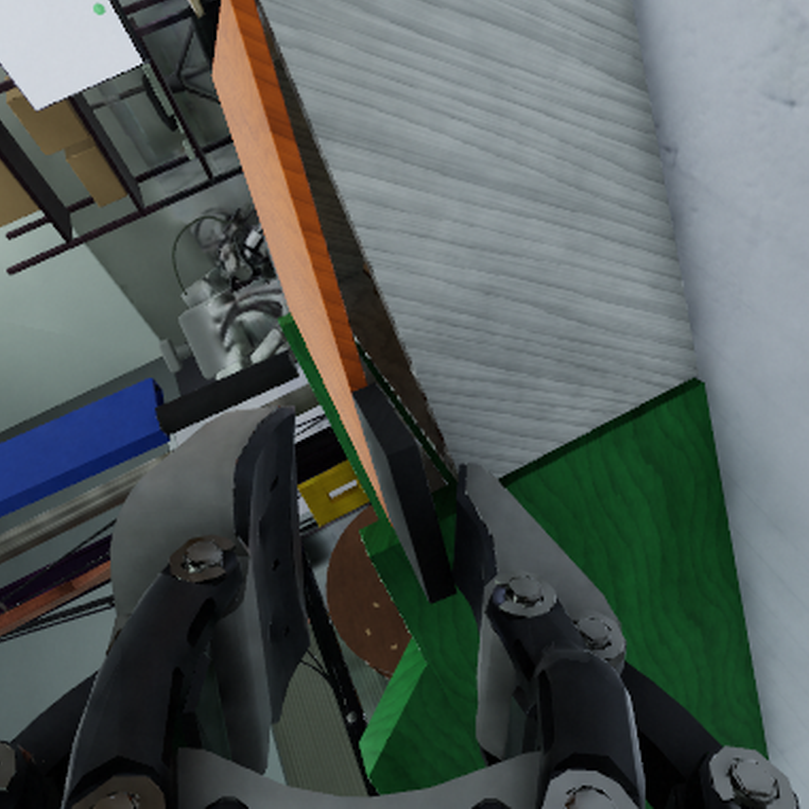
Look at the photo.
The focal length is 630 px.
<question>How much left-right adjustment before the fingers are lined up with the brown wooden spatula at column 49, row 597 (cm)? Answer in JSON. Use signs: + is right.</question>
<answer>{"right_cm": -23.5}</answer>
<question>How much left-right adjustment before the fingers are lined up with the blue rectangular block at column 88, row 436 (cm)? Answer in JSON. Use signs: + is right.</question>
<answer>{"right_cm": -20.2}</answer>
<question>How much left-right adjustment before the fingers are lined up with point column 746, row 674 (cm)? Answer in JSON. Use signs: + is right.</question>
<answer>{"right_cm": 12.1}</answer>
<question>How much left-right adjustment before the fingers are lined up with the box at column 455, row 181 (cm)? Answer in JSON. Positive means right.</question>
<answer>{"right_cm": 1.5}</answer>
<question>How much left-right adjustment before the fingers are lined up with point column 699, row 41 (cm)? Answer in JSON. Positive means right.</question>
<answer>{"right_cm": 5.8}</answer>
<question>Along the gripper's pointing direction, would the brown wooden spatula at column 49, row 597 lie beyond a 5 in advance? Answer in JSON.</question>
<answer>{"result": true}</answer>
